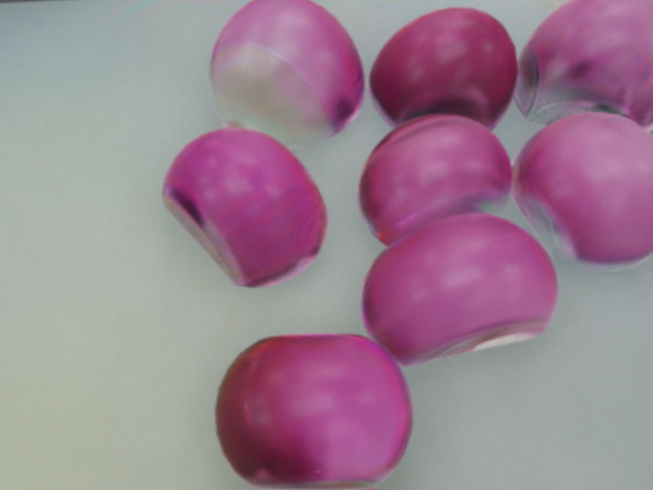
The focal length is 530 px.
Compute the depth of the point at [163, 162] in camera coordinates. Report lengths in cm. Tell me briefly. The distance from the camera to the point at [163, 162] is 16.5 centimetres.
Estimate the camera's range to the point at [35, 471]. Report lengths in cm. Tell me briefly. Relative to the camera, the point at [35, 471] sits at a depth of 12.2 centimetres.
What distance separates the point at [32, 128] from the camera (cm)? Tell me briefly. The point at [32, 128] appears at a camera distance of 16.8 centimetres.
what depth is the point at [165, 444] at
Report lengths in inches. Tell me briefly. Looking through the camera, the point at [165, 444] is about 5.0 inches away.
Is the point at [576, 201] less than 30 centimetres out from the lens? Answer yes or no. Yes.
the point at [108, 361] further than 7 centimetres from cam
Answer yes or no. Yes.
